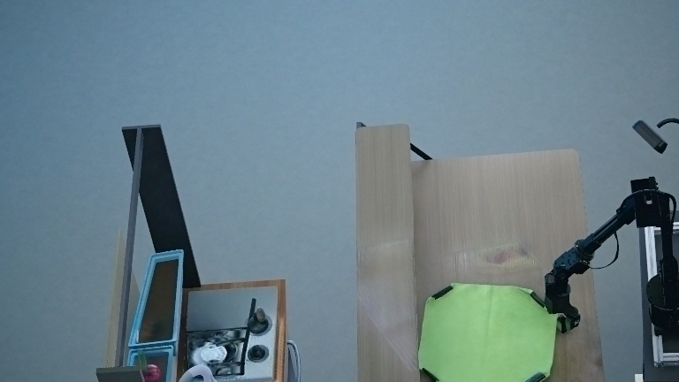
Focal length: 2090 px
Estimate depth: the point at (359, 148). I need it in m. 4.70
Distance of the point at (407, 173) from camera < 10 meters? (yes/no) yes
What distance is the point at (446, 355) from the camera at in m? 4.45
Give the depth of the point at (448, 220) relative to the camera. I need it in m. 4.70
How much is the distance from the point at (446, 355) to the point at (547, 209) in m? 0.46
